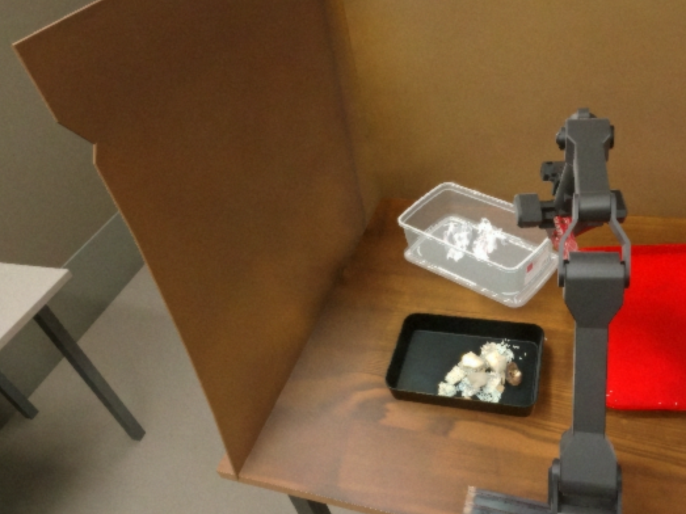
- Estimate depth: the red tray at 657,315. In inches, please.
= 41.1
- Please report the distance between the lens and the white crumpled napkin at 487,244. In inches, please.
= 49.7
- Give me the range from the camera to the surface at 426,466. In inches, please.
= 36.5
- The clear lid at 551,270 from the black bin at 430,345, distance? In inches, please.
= 12.8
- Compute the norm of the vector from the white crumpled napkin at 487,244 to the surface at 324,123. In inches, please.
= 17.4
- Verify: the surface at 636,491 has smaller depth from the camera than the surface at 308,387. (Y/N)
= Y.
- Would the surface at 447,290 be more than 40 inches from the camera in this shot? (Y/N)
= Y.
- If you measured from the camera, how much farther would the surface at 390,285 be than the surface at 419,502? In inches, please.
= 15.3
